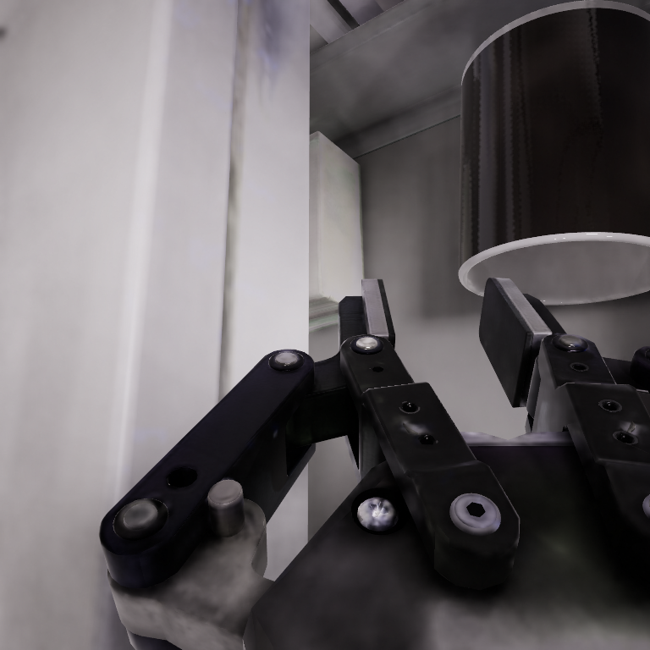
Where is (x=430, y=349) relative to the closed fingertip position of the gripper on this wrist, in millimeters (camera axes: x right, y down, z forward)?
(27, 19, 142)

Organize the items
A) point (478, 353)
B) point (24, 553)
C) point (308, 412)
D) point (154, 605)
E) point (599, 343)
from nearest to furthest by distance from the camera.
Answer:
point (154, 605)
point (308, 412)
point (24, 553)
point (599, 343)
point (478, 353)

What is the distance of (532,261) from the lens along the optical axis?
0.28m

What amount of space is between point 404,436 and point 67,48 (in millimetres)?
214

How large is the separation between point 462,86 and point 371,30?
0.259ft

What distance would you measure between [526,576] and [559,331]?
0.08m

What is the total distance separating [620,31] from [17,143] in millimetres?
244

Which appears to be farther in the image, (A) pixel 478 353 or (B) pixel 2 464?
(A) pixel 478 353

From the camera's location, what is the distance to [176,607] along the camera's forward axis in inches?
3.03

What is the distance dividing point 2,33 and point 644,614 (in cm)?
33.7

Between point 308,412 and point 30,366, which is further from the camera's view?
point 30,366

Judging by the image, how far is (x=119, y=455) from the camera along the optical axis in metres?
0.14

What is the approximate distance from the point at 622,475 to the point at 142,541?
0.07 metres

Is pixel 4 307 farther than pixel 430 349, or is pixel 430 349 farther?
pixel 430 349

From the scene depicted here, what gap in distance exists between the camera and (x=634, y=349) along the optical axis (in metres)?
0.25

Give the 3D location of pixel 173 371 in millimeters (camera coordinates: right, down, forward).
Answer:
(-43, 13, 156)

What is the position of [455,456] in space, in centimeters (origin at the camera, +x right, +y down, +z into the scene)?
(2.0, 2.0, 8.4)

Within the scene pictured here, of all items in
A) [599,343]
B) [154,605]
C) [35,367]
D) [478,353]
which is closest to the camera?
[154,605]

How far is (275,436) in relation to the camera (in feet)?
0.35

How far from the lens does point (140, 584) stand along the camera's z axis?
0.08 meters

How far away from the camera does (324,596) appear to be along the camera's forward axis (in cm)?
7.2

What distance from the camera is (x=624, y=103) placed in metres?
0.20

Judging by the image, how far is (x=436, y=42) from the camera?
306 mm

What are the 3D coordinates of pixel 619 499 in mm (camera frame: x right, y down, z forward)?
(40, 24, 74)

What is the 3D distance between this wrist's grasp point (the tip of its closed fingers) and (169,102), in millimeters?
105

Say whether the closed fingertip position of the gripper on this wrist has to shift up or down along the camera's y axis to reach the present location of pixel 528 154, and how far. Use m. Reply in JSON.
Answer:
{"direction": "up", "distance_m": 0.059}

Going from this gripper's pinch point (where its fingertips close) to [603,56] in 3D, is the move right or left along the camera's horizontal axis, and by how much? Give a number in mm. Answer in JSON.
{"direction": "right", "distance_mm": 73}
